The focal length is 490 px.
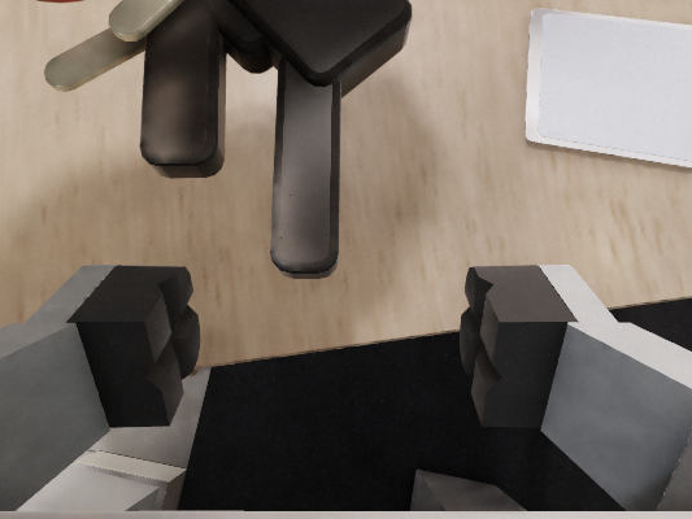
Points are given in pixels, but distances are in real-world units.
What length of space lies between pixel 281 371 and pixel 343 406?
0.13m

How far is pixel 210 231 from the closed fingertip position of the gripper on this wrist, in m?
0.10

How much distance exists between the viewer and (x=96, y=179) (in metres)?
0.17

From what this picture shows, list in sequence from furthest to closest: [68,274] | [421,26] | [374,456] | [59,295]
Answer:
[374,456]
[421,26]
[68,274]
[59,295]

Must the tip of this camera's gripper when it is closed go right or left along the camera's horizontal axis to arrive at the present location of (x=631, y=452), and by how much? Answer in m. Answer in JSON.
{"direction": "right", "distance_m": 0.035}

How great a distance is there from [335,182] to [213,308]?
88 millimetres

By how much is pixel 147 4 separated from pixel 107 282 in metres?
0.06

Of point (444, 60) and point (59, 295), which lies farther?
point (444, 60)

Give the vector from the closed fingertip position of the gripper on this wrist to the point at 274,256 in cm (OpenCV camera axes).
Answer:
(-1.1, -0.7, 1.1)

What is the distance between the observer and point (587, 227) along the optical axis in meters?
0.17

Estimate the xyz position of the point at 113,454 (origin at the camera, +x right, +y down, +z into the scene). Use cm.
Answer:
(-40.4, 34.0, 86.3)

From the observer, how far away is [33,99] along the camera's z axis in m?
0.18

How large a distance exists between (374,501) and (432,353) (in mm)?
275

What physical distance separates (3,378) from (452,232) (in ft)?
0.46

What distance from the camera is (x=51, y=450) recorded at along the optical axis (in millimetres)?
61

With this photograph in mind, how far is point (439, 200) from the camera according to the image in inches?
6.83

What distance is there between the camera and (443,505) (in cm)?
64.7

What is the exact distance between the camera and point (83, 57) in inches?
4.14

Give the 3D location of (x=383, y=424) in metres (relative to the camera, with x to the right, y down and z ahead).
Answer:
(0.068, 0.296, 0.880)

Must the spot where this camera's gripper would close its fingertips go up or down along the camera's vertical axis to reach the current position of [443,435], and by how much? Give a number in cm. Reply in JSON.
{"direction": "down", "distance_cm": 30.7}

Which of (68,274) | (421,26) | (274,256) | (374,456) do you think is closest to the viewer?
(274,256)

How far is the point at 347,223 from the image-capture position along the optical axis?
0.562 ft

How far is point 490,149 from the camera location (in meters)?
0.18

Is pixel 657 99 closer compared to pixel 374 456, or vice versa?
pixel 657 99

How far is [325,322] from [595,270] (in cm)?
9.5

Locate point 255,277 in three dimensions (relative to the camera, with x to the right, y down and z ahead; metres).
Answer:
(-0.031, 0.006, 0.167)
